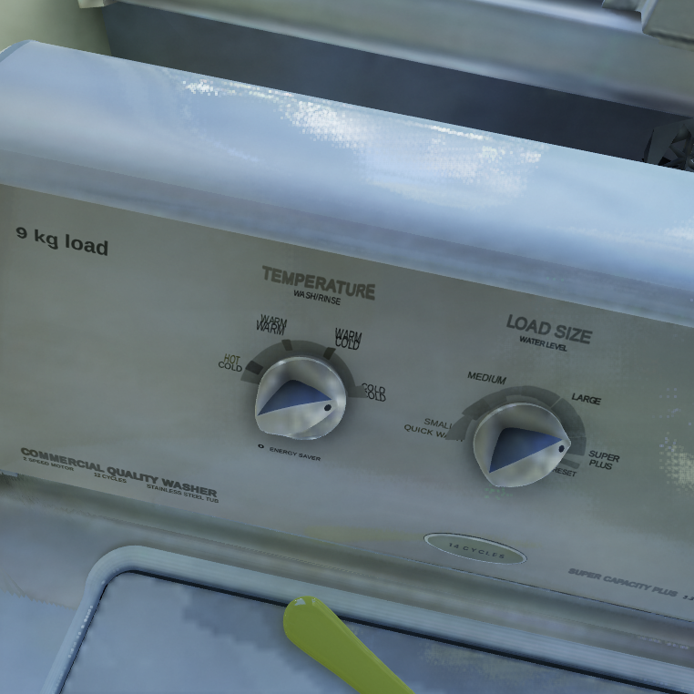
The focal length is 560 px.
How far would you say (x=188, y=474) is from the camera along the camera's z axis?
26.9 cm

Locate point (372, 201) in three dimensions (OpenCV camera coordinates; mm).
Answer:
(9, -53, 205)

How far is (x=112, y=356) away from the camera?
249 millimetres

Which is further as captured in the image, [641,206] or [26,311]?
[26,311]

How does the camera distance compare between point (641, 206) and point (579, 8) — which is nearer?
point (641, 206)

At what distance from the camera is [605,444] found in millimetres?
242

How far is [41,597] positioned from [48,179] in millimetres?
199

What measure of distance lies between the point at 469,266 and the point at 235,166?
9.5 centimetres

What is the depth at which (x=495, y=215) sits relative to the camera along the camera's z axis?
0.205 m

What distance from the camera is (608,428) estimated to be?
240 mm

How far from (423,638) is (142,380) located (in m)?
0.189

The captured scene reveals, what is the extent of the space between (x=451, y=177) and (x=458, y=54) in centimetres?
21.2

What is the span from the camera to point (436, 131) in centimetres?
23.3

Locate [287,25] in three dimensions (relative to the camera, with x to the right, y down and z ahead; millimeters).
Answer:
(-41, -220, 384)

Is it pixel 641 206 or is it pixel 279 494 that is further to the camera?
pixel 279 494

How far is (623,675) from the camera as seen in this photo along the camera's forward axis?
0.283 m

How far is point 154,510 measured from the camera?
29.2 cm
